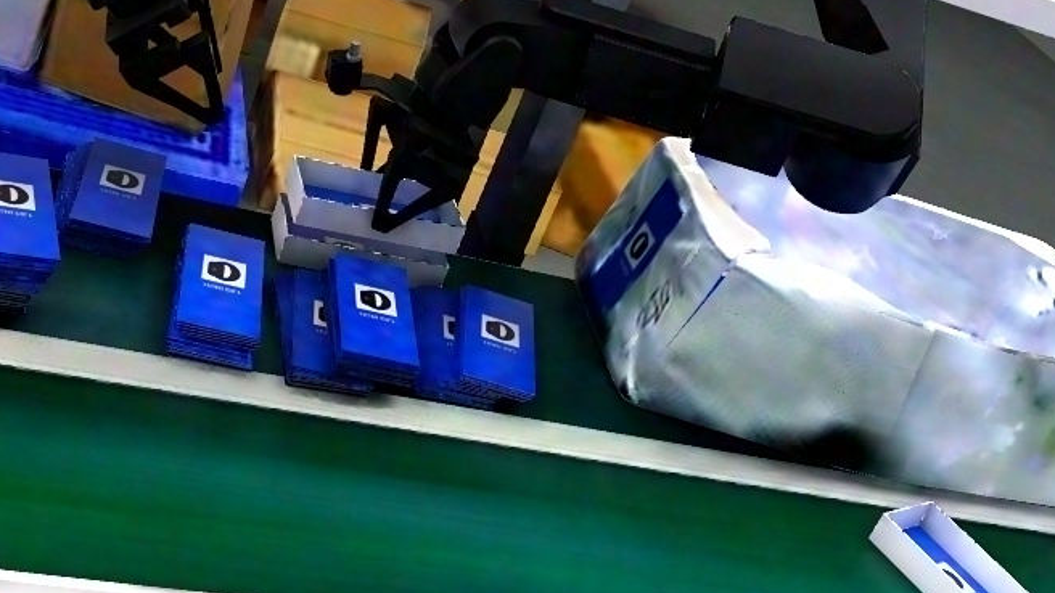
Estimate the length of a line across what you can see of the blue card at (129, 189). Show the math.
Real size ≈ 5.9 cm
Endpoints: (82, 177), (157, 197)
Apparent size = √((157 - 82)² + (197 - 177)²) = 78 px
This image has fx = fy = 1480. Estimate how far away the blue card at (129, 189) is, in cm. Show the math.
Distance = focal length × real size / apparent size = 1480 × 5.9 / 78 = 111.9 cm
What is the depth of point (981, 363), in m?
1.277
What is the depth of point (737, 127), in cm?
119.6
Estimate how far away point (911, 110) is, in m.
1.186
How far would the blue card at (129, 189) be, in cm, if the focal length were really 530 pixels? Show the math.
Distance = focal length × real size / apparent size = 530 × 5.9 / 78 = 40.1 cm
